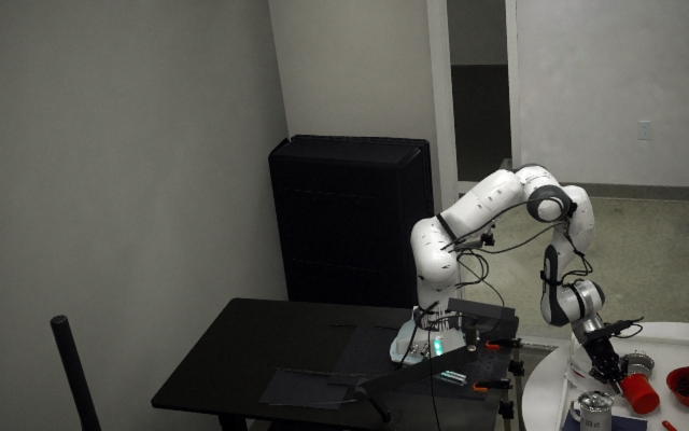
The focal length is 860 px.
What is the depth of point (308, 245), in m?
3.809
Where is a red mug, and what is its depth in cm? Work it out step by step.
Position in the image: (644, 400)
Edges: (627, 376), (650, 412)
Apparent span = √((650 - 627)² + (412 - 376)²) = 43 px
Real span ≈ 11.5 cm
Distance from the camera = focal length × real span / apparent span = 860 × 11.5 / 43 = 230.0 cm
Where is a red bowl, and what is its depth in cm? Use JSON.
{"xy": [685, 401], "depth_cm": 239.1}
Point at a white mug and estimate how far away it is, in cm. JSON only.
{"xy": [599, 421], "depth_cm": 228.1}
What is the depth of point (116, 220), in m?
2.795
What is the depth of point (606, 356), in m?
2.484
